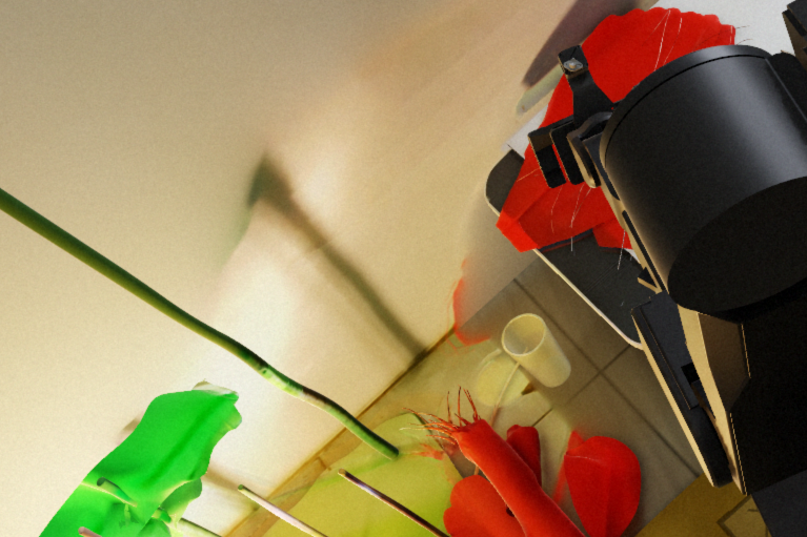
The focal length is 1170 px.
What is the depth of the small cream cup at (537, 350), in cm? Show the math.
Real size ≈ 6.0 cm
Opposite edges: (522, 366), (553, 335)
Size in the image = √((553 − 522)² + (366 − 335)²) = 44 px
Distance from the camera = focal length × real size / size in the image = 1170 × 6.0 / 44 = 159.5 cm
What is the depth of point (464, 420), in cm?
163.8
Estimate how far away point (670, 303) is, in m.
1.011
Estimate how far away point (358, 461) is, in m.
1.736
